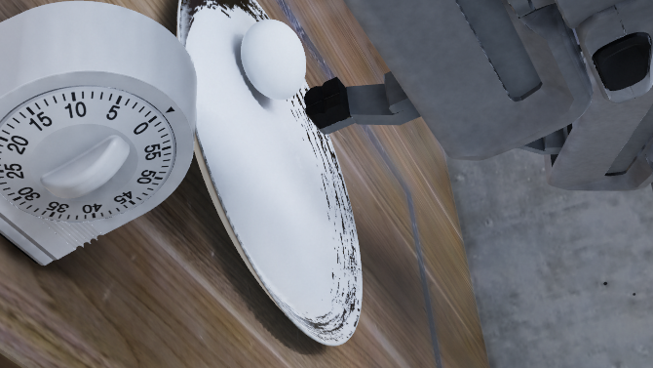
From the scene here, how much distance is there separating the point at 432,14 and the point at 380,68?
0.776 metres

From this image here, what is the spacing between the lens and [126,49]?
35.2 cm

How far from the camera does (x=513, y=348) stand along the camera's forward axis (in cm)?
119.0

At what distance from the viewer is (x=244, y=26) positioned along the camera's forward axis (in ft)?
2.366

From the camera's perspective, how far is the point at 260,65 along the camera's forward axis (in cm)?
68.4

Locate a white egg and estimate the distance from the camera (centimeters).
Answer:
(261, 57), 68.1 centimeters

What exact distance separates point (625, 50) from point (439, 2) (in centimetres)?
7.9

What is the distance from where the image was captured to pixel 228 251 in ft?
1.909

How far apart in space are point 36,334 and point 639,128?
0.434 m

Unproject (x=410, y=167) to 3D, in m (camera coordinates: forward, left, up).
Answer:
(1.148, -0.095, 0.019)

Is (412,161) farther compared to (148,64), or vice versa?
(412,161)

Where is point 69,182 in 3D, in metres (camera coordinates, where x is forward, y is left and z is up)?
(0.355, 0.088, 0.001)

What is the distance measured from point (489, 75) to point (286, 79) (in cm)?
27.7

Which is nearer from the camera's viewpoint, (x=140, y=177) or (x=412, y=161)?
(x=140, y=177)

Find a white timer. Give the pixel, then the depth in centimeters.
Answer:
[116,98], 35.0 centimeters

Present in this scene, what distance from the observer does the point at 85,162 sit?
0.356 m

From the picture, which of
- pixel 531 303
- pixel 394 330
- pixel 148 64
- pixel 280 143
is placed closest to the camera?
pixel 148 64

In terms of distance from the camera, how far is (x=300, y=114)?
0.775 m

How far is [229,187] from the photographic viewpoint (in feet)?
1.990
